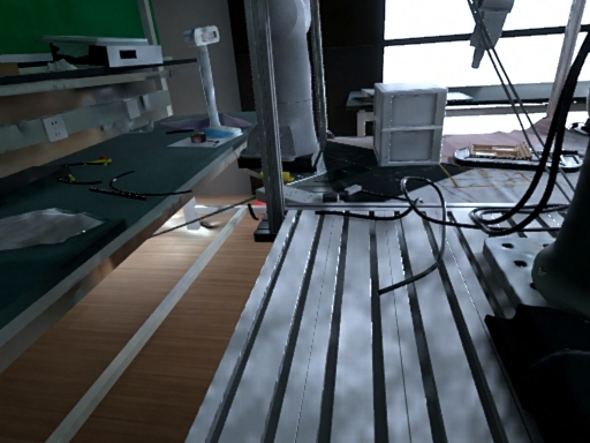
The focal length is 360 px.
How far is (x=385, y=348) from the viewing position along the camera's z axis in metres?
0.331

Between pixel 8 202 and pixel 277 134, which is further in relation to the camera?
pixel 8 202

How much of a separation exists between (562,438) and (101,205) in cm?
93.3

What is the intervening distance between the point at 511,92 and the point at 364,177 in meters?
1.578

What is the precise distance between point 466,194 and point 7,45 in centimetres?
149.1

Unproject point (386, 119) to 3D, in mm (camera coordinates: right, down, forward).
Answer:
(245, -273, 972)

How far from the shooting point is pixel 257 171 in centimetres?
102.7

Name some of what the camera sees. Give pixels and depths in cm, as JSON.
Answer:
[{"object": "desk lamp", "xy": [217, 132], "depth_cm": 149.5}, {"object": "white plastic drawer box", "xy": [400, 136], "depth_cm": 99.9}]

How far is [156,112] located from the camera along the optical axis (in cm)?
209.2

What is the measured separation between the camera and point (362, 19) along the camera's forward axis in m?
2.317

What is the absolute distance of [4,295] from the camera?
1.846 ft

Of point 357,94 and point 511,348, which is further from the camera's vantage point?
point 357,94

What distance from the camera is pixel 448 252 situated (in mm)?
472

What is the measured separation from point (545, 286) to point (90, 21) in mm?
1907

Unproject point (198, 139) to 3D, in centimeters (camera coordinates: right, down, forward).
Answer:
(-37.2, -31.8, 140.6)

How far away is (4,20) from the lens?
3.929ft

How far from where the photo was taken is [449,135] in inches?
50.94

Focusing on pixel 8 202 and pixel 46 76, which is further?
pixel 46 76
